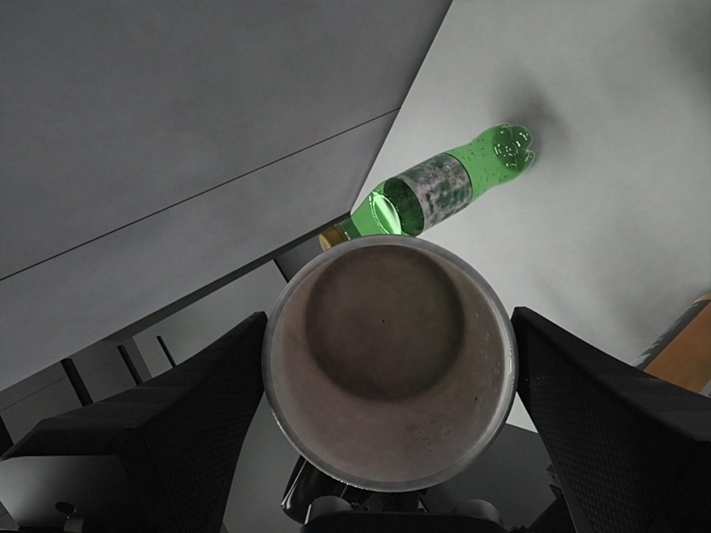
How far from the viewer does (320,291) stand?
18.9cm

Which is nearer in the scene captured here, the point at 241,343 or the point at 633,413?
the point at 633,413

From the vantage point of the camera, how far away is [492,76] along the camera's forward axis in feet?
1.148

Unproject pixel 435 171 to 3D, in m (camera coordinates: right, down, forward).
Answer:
(0.073, -0.087, 0.302)

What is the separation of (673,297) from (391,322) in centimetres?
29.9

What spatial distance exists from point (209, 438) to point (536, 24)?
38.4 centimetres

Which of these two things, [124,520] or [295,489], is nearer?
[124,520]

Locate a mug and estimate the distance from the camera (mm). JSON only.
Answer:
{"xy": [440, 380], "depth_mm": 178}

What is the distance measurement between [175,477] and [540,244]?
433 millimetres

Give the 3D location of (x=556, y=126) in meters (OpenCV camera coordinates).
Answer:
(0.194, -0.135, 0.319)

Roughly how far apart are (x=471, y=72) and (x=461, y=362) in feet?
1.118

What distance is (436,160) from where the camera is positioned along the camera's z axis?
31.2 cm

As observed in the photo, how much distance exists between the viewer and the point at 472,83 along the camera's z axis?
0.373 metres

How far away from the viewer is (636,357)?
0.369 meters

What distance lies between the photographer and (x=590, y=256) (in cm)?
35.5

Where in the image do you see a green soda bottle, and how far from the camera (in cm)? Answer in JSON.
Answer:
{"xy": [387, 212], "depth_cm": 28.8}

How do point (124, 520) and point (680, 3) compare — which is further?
point (680, 3)

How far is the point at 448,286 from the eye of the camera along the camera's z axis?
183mm

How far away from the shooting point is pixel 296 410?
12.3cm
